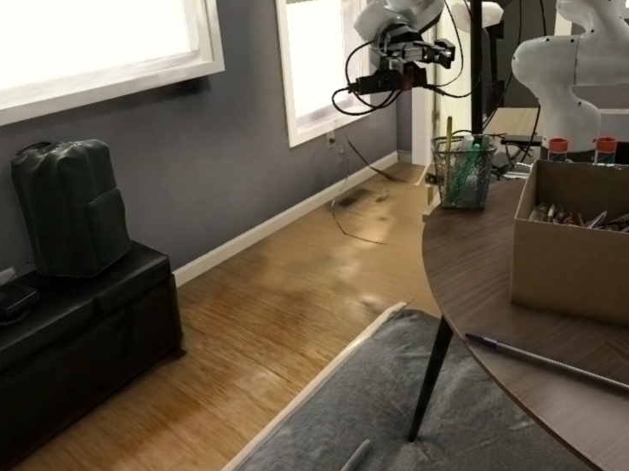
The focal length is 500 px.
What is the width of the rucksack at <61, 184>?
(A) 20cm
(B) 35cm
(B) 35cm

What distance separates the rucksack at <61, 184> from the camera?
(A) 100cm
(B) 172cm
(B) 172cm

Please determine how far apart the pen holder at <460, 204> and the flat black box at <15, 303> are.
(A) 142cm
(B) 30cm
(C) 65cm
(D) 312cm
(A) 142cm

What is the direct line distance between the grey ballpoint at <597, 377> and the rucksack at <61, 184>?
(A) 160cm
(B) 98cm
(A) 160cm

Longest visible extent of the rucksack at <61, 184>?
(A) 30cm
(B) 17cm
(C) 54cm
(C) 54cm

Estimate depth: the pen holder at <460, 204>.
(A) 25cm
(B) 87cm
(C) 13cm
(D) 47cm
(B) 87cm

